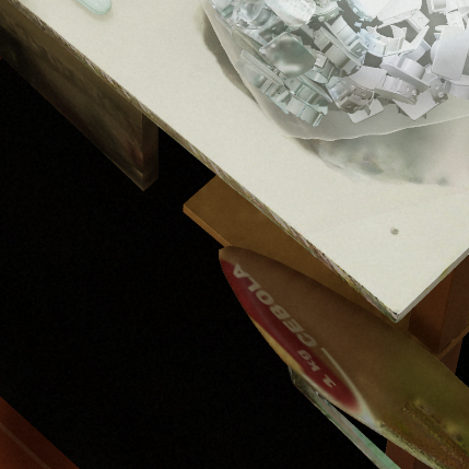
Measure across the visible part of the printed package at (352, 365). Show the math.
True span ≈ 9.2 cm
Endpoints: (329, 401), (383, 320)
Span in the image = sqrt((383 - 329)^2 + (401 - 320)^2) = 97 px
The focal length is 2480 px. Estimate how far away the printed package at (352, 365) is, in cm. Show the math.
Distance = focal length * true span / span in the image = 2480 * 9.2 / 97 = 235.2 cm
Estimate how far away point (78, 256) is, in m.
2.881
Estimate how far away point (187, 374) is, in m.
2.808
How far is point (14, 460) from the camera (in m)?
2.752
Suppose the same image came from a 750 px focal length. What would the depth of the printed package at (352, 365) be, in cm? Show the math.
Distance = focal length * true span / span in the image = 750 * 9.2 / 97 = 71.1 cm
